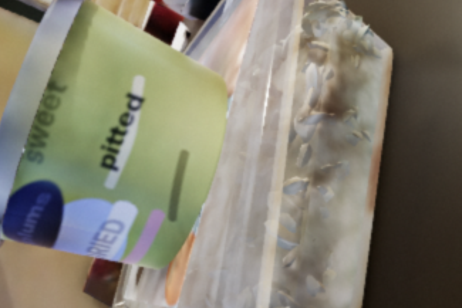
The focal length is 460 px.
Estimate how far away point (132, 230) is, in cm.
14.7
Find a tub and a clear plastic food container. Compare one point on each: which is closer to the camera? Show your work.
Tub: at (100, 85), depth: about 13.5 cm
Clear plastic food container: at (341, 63), depth: about 17.4 cm
Comparison: 13.5 < 17.4
Closer: tub
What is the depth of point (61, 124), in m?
0.13
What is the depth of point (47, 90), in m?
0.13
